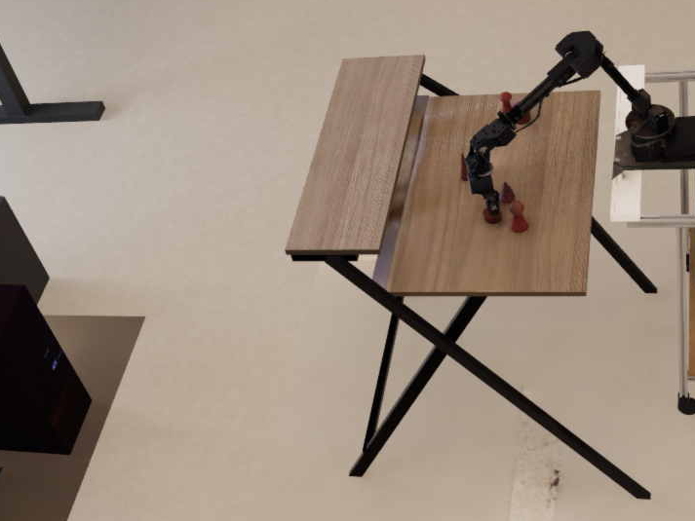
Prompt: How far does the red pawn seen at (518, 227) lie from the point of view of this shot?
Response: The red pawn seen at (518, 227) sits about 2.6 m away.

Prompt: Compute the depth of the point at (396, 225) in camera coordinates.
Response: I'd say 2.7 m.

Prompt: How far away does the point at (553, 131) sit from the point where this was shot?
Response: It's 2.8 m away.

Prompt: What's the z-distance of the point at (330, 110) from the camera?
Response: The depth is 2.8 m.

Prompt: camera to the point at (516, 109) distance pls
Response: About 2.5 m.

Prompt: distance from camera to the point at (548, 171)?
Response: I'd estimate 2.7 m.

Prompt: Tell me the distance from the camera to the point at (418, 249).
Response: It's about 2.6 m away.

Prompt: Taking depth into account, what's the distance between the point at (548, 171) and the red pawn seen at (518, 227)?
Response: 0.2 m

